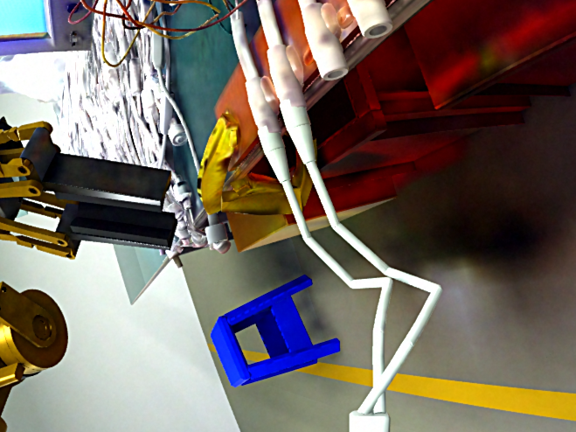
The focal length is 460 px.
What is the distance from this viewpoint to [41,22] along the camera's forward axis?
1.246ft

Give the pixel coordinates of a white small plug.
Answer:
[294, 122]

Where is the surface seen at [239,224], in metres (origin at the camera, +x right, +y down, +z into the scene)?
(-0.161, 0.026, 1.523)

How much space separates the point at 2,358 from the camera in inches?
13.41

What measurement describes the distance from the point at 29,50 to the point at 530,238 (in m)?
1.006

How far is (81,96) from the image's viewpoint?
0.687 m

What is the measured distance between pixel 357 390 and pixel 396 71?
1533 mm

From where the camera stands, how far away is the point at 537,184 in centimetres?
89.6

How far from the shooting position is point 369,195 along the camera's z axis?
131.0 cm

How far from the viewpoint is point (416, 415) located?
150.7cm

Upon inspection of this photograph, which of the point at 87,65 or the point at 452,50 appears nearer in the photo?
the point at 452,50

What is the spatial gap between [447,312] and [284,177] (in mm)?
1144

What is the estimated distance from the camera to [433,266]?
1270 mm

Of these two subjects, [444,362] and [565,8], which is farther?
[444,362]

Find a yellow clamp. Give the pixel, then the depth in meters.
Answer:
(214, 163), 0.330 meters

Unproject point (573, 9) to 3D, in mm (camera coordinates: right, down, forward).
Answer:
(314, -257, 420)

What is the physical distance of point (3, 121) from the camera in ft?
0.926

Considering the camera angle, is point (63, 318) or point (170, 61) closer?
point (63, 318)

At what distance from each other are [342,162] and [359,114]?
31.9cm

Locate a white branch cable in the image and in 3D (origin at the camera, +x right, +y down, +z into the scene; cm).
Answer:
(402,353), at (4.6, 5.5, 17.3)
